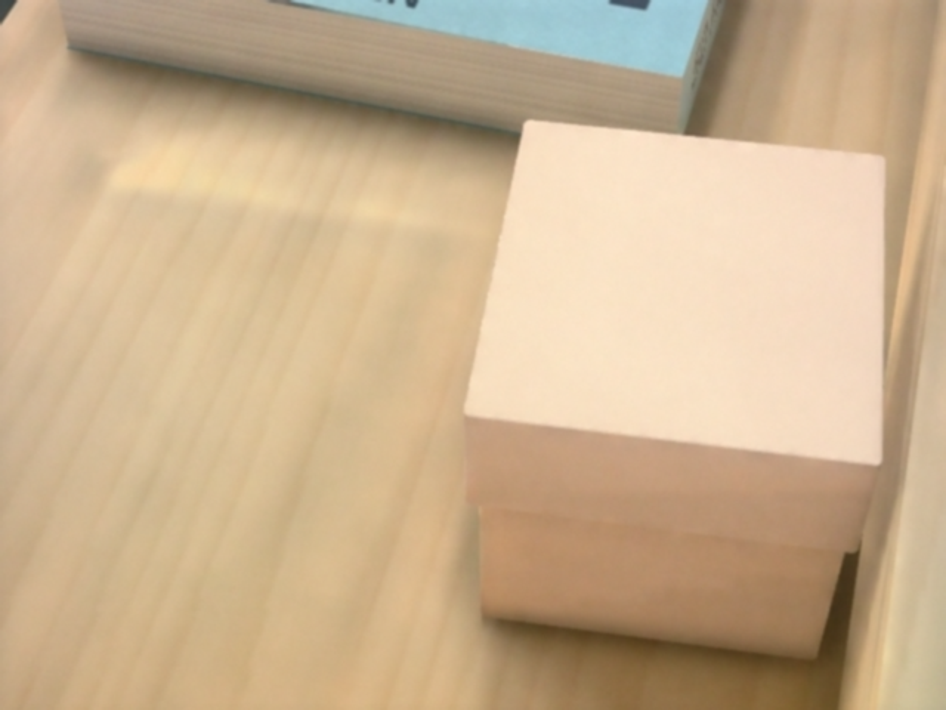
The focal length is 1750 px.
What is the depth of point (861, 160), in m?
0.26
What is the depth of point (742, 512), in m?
0.24
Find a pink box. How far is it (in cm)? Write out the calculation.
Pixel: (677, 348)
Edges: (485, 306), (883, 356)
Size in pixels = sqrt((883 - 485)^2 + (356 - 306)^2) = 401 px
Real size: about 5.5 cm
Distance from the camera = focal length * real size / size in pixels = 1750 * 5.5 / 401 = 24.0 cm
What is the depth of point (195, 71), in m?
0.35
